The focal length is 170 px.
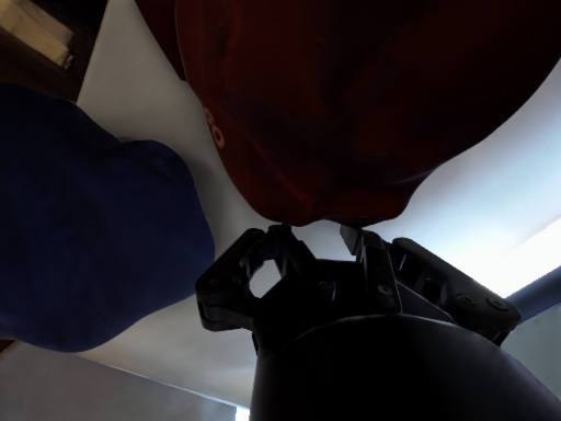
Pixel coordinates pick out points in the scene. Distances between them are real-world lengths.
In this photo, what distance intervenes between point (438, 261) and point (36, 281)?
23.2 centimetres

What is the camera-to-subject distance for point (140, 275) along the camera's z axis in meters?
0.140

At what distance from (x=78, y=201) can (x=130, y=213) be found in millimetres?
24

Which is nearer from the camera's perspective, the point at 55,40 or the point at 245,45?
the point at 245,45

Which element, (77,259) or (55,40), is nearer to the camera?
(77,259)

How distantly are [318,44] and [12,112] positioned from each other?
0.139 metres

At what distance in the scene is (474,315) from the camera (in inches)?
2.79

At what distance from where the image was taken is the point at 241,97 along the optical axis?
103 mm

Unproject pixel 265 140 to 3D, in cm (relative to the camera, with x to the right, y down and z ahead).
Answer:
(-1.0, -4.8, 11.9)

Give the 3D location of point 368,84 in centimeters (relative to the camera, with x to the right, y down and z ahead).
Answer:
(4.2, -6.0, 8.2)

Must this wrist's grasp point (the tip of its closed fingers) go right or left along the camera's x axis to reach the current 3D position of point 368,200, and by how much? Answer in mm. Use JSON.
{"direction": "right", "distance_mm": 31}

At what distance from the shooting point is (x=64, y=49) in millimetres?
700

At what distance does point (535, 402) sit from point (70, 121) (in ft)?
0.602

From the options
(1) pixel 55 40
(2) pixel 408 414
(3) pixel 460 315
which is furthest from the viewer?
(1) pixel 55 40

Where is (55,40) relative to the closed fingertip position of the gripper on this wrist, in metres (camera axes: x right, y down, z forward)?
(-0.931, -0.687, 0.514)

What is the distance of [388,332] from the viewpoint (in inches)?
1.40

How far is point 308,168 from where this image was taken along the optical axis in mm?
127

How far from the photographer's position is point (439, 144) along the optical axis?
8.7 cm

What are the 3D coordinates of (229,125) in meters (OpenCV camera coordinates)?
(-0.034, -0.057, 0.117)

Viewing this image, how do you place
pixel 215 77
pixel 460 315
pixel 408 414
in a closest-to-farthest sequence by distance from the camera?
pixel 408 414
pixel 460 315
pixel 215 77

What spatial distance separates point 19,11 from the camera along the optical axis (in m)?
0.654

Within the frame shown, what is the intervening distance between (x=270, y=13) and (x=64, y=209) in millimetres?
152

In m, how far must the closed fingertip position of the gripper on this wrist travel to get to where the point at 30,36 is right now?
1.337

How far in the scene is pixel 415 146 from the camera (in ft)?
0.294

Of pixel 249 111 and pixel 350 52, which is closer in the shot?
pixel 350 52

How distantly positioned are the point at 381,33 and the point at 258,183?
0.319ft

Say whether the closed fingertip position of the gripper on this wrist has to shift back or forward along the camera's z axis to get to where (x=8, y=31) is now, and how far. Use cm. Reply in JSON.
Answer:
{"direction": "forward", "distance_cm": 50.0}
